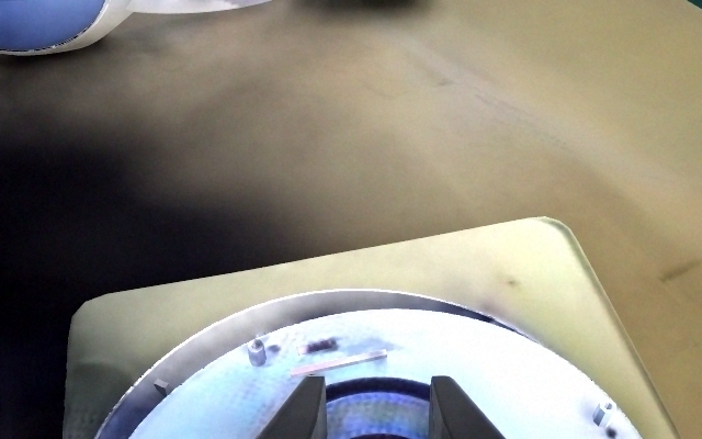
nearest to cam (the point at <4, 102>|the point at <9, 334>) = the point at <9, 334>
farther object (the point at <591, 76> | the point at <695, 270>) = the point at <591, 76>
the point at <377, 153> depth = 24.2 cm
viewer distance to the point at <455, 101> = 25.8 cm
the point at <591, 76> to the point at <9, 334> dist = 20.4 cm
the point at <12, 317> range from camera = 20.2 cm
